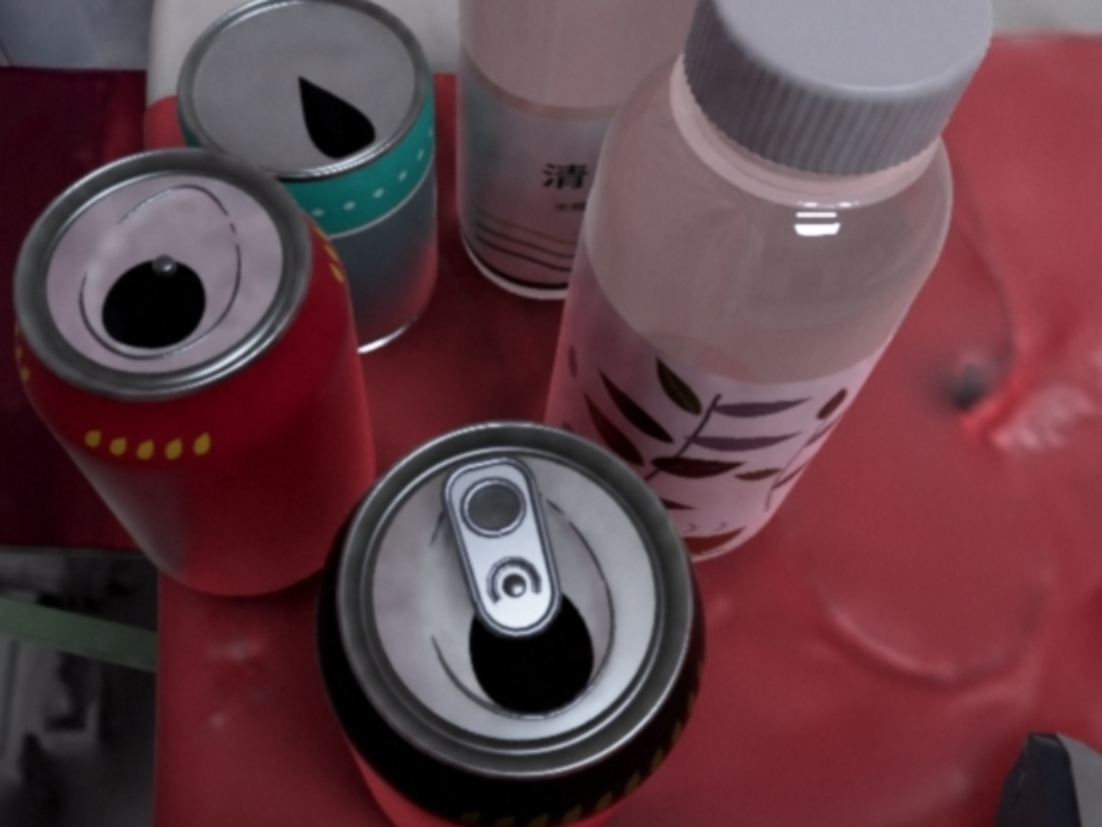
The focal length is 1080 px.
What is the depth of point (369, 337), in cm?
31.5
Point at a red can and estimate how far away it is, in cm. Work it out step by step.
Position in the image: (435, 601)
Edges: (417, 446), (604, 818)
Apparent span = √((604 − 417)² + (818 − 446)²) = 416 px
Real span ≈ 6.5 cm
Distance from the camera = focal length × real span / apparent span = 1080 × 6.5 / 416 = 16.9 cm
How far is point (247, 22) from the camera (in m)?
0.278
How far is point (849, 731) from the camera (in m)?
0.266
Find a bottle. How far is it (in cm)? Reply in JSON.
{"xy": [673, 272], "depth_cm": 18.1}
